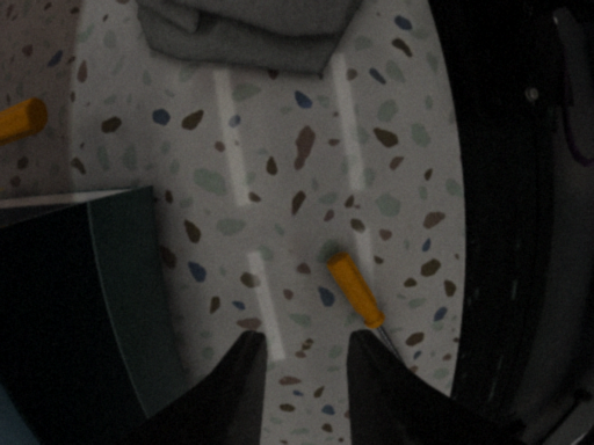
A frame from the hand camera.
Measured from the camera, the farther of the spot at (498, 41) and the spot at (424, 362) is the spot at (424, 362).
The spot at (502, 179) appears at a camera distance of 8 in.
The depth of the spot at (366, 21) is 7 in.
